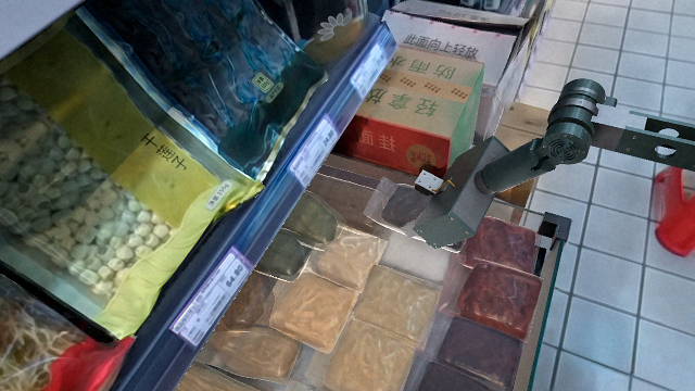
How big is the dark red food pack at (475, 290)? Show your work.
True span ≈ 14.8 cm
Edges: (443, 279), (535, 310)
Span in pixels = √((535 − 443)² + (310 − 279)²) = 97 px
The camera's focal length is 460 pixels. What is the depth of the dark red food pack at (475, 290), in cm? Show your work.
Depth = focal length × true span ÷ span in pixels = 460 × 14.8 ÷ 97 = 70.2 cm
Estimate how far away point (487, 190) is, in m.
0.577
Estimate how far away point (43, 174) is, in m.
0.366
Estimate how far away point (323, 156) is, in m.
0.570
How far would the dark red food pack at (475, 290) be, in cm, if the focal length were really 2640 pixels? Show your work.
Depth = focal length × true span ÷ span in pixels = 2640 × 14.8 ÷ 97 = 402.8 cm
